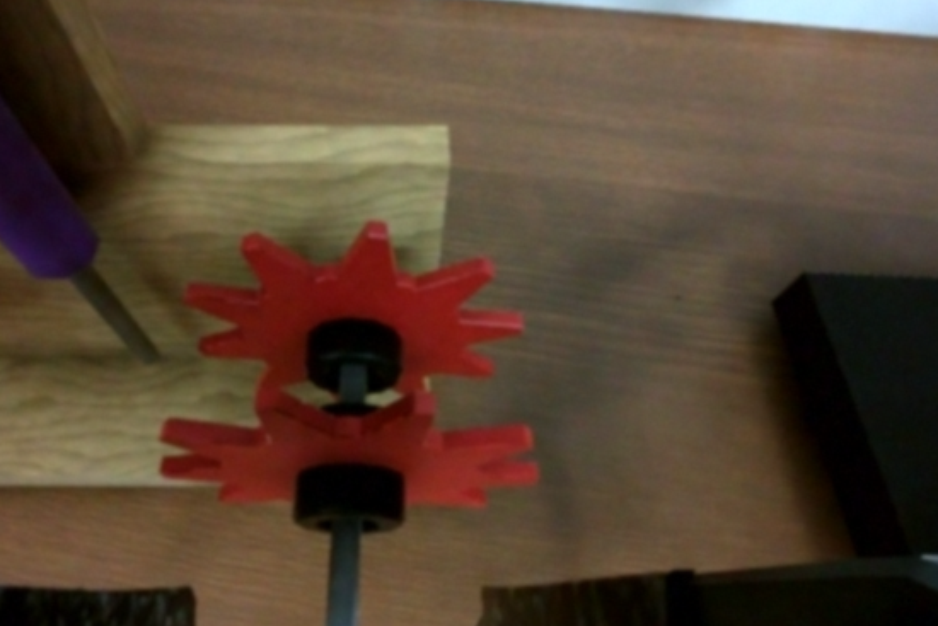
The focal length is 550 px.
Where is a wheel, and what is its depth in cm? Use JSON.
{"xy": [324, 444], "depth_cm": 10.2}
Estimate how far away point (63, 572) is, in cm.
17.9
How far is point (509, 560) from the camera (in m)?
0.18
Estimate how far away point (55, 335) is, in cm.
19.1
